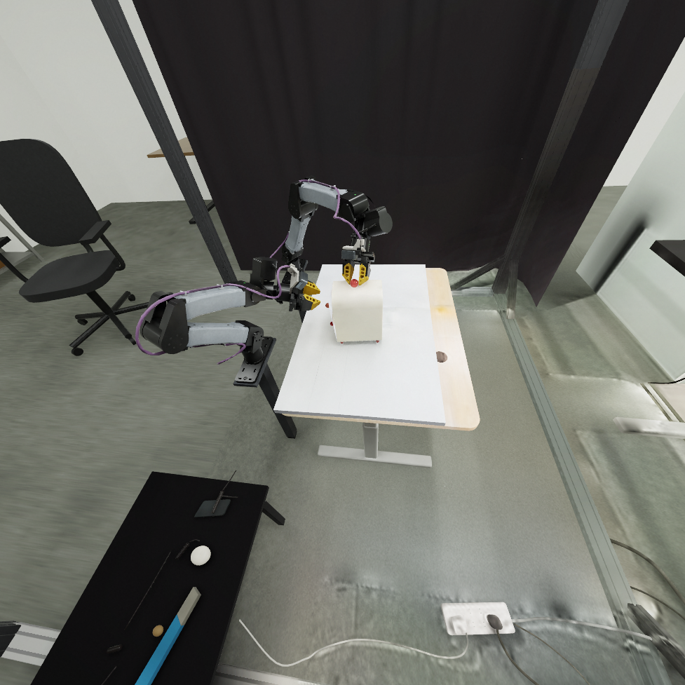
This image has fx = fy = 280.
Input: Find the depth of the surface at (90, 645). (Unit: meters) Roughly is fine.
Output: 0.71 m
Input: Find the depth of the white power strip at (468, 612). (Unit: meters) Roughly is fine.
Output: 0.91 m
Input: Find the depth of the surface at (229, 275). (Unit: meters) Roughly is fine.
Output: 2.14 m
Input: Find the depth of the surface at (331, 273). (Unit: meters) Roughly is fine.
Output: 1.32 m
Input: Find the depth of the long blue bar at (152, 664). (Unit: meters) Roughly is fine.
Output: 0.67 m
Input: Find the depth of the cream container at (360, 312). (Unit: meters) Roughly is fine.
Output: 0.87 m
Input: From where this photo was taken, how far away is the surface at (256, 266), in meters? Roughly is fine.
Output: 0.82 m
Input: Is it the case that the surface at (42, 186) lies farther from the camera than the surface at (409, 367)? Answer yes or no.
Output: yes
